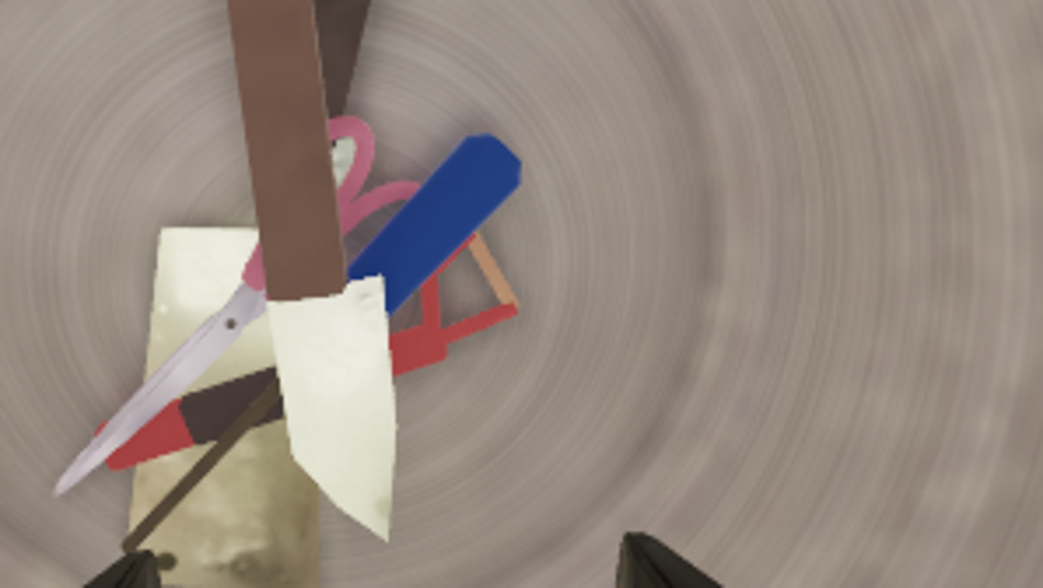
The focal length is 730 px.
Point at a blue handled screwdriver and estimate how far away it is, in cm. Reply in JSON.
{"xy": [418, 229], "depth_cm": 27.1}
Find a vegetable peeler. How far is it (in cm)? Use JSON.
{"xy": [162, 428], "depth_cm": 29.1}
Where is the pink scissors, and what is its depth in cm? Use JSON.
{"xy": [162, 379], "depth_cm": 28.2}
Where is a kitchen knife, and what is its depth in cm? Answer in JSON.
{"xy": [278, 22], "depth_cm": 24.3}
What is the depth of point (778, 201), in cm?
29.6
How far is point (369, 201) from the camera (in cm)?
28.5
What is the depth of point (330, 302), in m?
0.262
